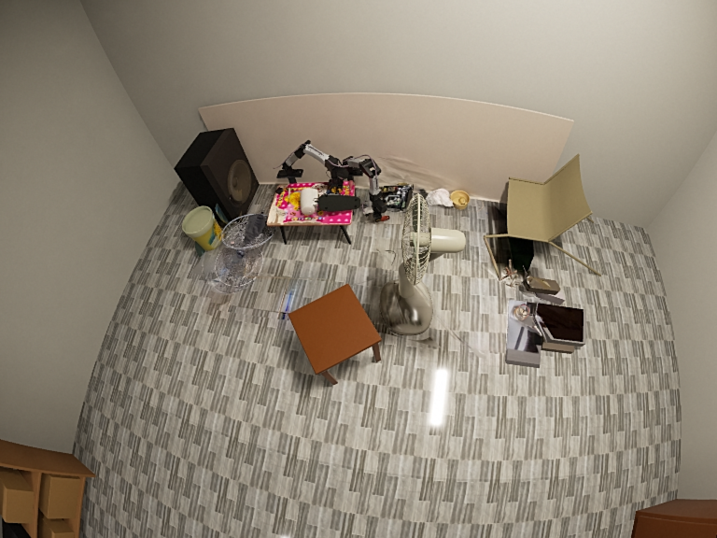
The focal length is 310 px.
the black loudspeaker located at (223, 174) distance to camera: 220 cm
the pedestal fan located at (408, 303) depth: 195 cm
the yellow container located at (204, 234) z-depth: 227 cm
distance from camera to the point at (451, 460): 151 cm
measured distance the point at (332, 116) to the black loudspeaker located at (223, 174): 94 cm
nearer of the point at (273, 11) and the point at (374, 249): the point at (273, 11)
nearest pick (the point at (450, 473), the point at (332, 116)): the point at (450, 473)
nearer item, the point at (590, 274) vs the point at (575, 124): the point at (575, 124)
